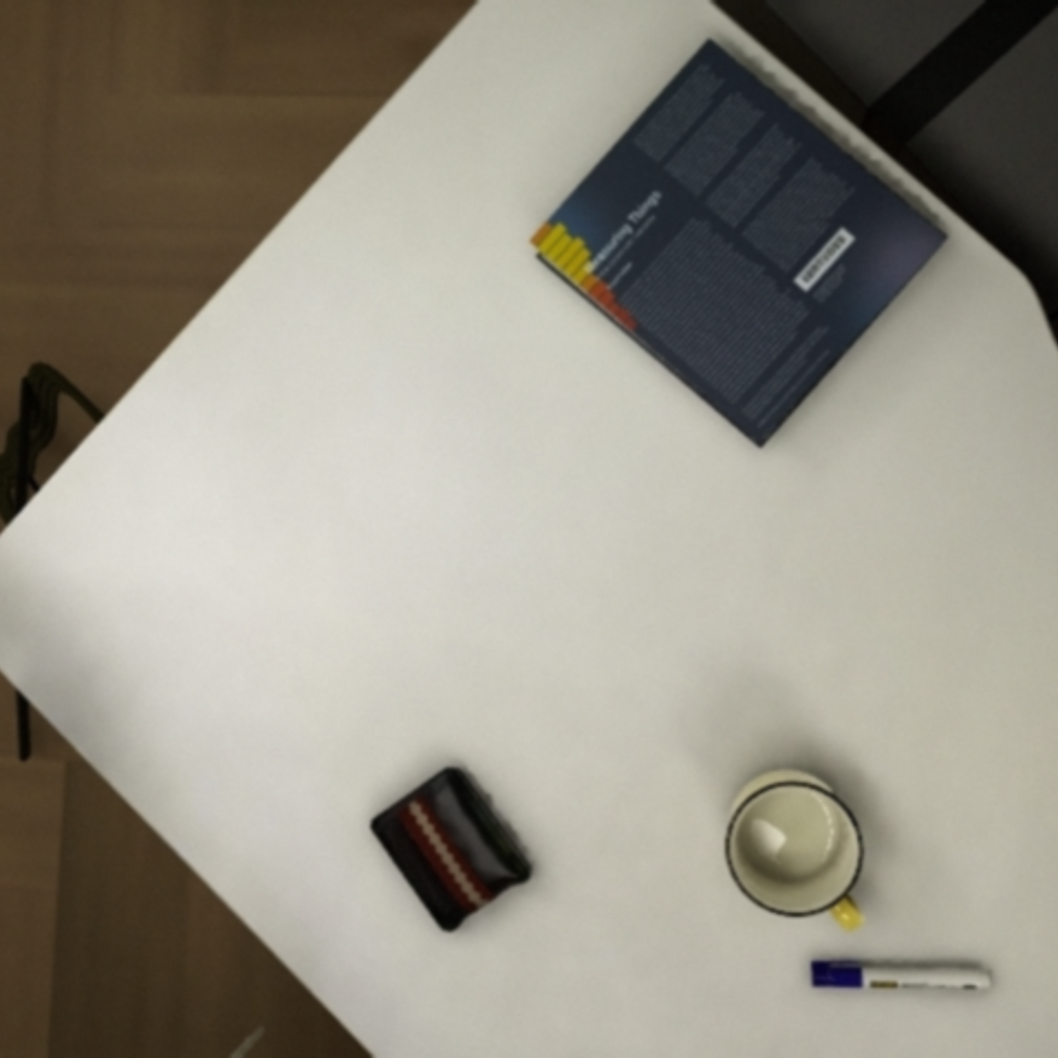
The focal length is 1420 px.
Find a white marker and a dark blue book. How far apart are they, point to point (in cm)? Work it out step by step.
White marker: pixel (920, 975), depth ≈ 107.3 cm
Dark blue book: pixel (730, 278), depth ≈ 107.2 cm
Difference in the image plane ≈ 54.4 cm
Depth difference = 107.3 − 107.2 = 0.1 cm
Total distance = √(difference in the image plane² + depth difference²) = √(54.4² + 0.1²) = 54.4 cm
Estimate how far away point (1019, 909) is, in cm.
107.7
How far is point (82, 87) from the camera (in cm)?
196.7
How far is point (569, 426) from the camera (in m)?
1.13
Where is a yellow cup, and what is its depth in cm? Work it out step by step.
Position in the image: (787, 871)
Opposite edges: (794, 771), (794, 916)
Size in pixels = 916 − 771 = 145 px
Physical size ≈ 10.7 cm
Distance = focal length × physical size ÷ size in pixels = 1420 × 10.7 ÷ 145 = 104.8 cm
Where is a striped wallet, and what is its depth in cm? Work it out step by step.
Position in the image: (448, 840)
Opposite edges: (411, 791), (489, 902)
Size in pixels = √((489 − 411)² + (902 − 791)²) = 136 px
Physical size ≈ 10.5 cm
Distance = focal length × physical size ÷ size in pixels = 1420 × 10.5 ÷ 136 = 109.6 cm
